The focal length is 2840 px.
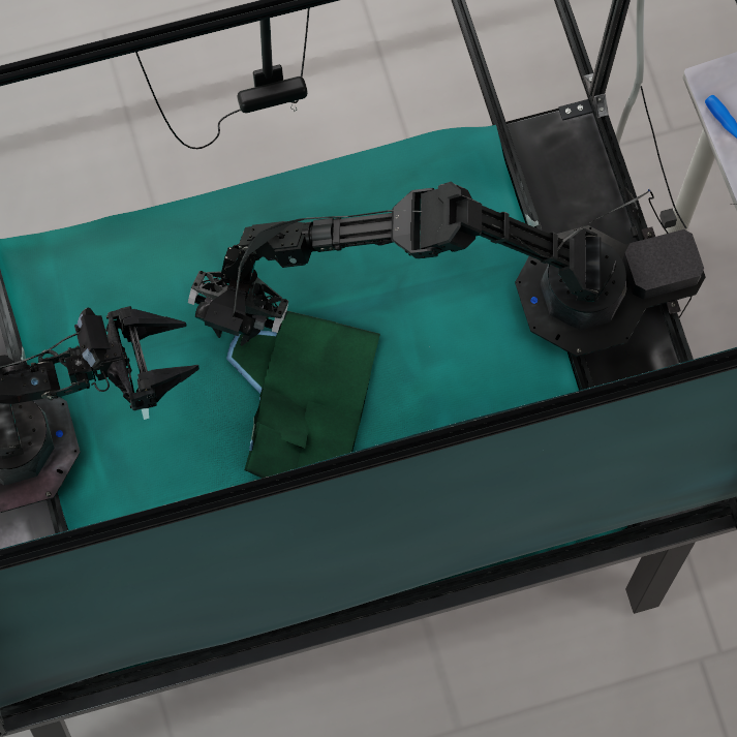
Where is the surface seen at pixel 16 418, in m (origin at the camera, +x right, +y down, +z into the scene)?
(-0.544, 0.076, 4.392)

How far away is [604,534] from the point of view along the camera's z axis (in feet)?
14.703

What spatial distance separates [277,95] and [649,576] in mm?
1469

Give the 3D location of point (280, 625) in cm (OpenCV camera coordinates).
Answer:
(-13.4, 39.2, 433.0)

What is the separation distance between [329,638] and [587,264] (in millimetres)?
708

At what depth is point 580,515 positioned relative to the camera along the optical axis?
4211 mm

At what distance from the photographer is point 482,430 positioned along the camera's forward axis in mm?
3466

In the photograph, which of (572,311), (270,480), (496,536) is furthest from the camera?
(572,311)

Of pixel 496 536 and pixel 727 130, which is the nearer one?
pixel 496 536

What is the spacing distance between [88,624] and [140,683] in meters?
0.473

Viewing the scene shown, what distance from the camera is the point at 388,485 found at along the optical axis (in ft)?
12.064

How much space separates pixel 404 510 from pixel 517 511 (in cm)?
27.3

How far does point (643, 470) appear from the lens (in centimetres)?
402.6

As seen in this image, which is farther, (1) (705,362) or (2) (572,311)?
(2) (572,311)

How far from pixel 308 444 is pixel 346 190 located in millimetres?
443

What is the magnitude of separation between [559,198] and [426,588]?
27.36 inches

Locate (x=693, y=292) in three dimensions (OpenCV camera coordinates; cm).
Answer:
(52.1, -12.3, 455.8)

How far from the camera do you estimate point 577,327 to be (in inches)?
178.17

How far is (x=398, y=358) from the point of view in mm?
4559

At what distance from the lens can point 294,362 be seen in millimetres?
4536

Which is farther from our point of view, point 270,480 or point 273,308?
point 273,308

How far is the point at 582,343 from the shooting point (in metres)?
4.529

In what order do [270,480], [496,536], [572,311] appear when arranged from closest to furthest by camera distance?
[270,480], [496,536], [572,311]
